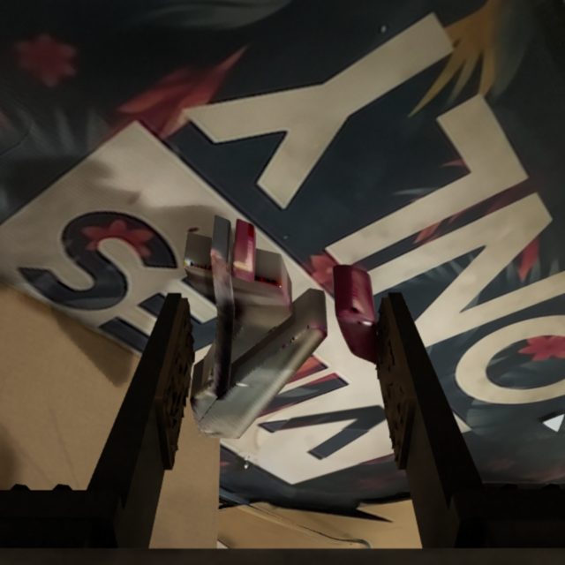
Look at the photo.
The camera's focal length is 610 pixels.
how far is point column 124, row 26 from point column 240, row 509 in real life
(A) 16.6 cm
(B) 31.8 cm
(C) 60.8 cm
B

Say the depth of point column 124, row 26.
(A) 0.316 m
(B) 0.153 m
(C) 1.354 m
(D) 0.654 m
B

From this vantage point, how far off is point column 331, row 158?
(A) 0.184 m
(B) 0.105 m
A

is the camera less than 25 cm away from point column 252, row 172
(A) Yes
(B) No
A

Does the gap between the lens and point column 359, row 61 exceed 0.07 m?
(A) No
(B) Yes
B

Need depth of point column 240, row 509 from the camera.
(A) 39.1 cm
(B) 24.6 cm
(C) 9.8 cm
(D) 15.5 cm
A

